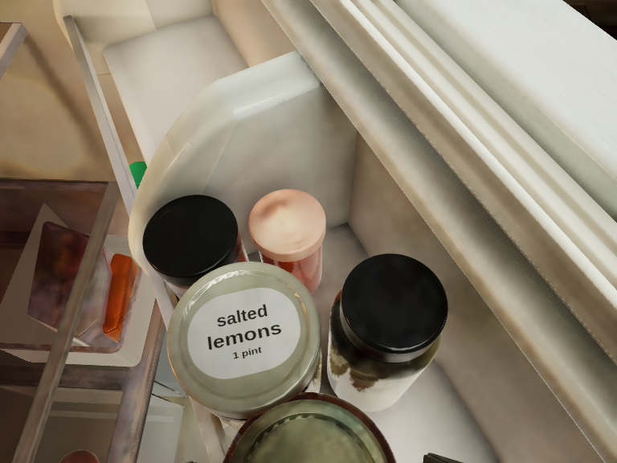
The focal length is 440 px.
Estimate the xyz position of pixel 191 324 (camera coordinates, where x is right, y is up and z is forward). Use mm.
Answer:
(-51, -40, 190)

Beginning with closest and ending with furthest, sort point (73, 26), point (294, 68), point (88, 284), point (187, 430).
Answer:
point (294, 68) < point (73, 26) < point (88, 284) < point (187, 430)

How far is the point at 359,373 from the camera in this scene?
18.4 cm

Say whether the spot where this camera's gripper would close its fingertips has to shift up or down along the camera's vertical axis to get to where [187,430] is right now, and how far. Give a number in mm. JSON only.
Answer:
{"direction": "down", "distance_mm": 352}

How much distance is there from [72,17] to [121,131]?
0.248 m

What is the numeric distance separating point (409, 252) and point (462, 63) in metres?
0.123

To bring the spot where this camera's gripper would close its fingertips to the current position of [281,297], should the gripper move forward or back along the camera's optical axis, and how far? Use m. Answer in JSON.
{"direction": "forward", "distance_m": 0.050}

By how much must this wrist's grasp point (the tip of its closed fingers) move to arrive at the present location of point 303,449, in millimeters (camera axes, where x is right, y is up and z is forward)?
(-3, 0, 13)

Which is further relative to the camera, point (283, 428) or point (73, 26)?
point (73, 26)

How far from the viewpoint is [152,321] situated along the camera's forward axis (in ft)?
2.711

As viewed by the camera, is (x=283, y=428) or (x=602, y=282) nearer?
(x=602, y=282)

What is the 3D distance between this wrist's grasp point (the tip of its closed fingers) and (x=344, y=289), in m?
0.063

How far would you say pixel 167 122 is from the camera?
0.384 m

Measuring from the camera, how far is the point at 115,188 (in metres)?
0.744

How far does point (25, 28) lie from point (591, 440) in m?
0.620

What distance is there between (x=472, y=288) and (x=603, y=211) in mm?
88

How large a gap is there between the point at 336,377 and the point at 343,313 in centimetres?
7.3

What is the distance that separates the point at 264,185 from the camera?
0.840 ft

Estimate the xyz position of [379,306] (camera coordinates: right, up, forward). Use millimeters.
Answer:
(27, -29, 168)

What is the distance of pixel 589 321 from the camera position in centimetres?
11.0

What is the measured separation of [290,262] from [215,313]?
0.200ft

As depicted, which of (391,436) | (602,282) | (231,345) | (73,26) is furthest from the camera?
(73,26)

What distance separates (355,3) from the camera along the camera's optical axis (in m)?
0.166

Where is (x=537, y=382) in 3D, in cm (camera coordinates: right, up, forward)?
(9.3, -6.1, 17.9)

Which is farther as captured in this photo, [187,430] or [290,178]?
[187,430]

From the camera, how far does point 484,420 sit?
9.55 inches

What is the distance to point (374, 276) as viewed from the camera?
174mm
